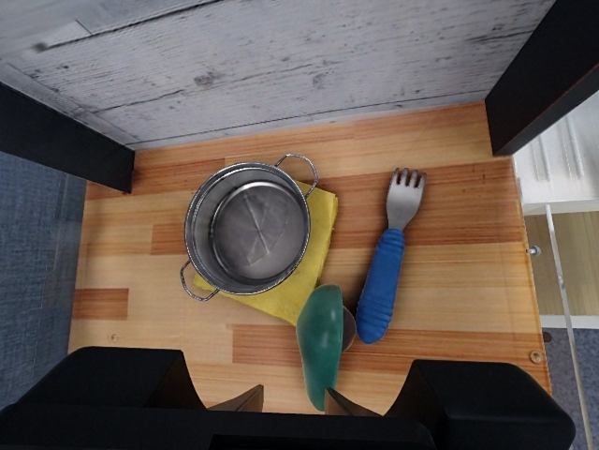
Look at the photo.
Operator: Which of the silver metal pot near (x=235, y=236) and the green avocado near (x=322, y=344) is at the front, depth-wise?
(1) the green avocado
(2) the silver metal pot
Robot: 1
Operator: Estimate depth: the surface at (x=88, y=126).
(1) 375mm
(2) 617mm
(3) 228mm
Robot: 3
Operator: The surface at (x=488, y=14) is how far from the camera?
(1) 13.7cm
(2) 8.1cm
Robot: 1
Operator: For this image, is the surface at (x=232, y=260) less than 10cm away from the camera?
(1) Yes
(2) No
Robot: 2
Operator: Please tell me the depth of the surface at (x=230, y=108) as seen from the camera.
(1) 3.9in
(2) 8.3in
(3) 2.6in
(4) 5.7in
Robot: 2
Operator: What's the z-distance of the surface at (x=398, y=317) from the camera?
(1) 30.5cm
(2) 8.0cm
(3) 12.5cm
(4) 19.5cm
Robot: 4
